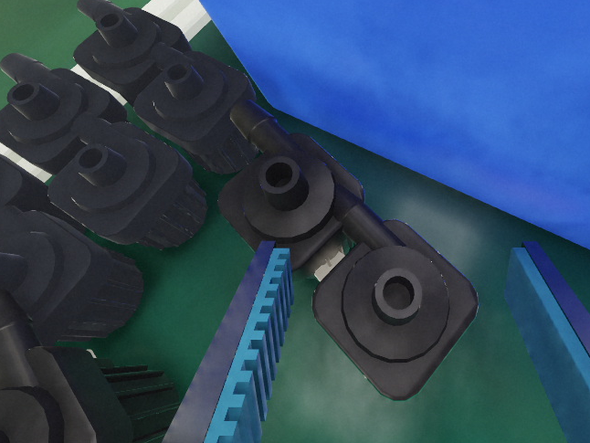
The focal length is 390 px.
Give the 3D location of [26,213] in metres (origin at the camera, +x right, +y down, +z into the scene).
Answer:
(-0.095, -0.007, 0.168)

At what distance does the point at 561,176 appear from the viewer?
12.4 cm

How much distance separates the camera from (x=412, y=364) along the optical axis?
0.113m

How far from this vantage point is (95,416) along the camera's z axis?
5.09 inches

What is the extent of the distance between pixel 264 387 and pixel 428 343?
0.048 meters

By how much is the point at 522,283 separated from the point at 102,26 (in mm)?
189

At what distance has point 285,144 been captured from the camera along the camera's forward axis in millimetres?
137

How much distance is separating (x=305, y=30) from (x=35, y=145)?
121 mm

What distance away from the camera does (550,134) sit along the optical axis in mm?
105

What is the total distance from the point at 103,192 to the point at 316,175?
0.269 ft

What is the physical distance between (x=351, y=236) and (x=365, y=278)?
0.052 feet

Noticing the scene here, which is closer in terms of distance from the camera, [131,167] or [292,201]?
[292,201]

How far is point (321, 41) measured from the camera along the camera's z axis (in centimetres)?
12.7

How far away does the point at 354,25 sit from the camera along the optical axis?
0.108 m

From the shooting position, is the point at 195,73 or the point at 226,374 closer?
the point at 226,374

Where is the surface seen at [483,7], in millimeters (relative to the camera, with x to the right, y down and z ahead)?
(43, -49, 75)

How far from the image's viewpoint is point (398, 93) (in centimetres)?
13.2

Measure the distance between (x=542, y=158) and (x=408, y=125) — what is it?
0.174 ft

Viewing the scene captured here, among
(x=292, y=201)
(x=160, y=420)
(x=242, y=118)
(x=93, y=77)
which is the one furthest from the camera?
(x=93, y=77)

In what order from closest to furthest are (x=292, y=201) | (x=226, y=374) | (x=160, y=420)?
(x=226, y=374), (x=292, y=201), (x=160, y=420)

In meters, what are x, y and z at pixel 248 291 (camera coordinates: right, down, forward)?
(-0.008, 0.013, 0.089)

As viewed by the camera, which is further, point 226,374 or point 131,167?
point 131,167

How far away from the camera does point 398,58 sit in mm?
111
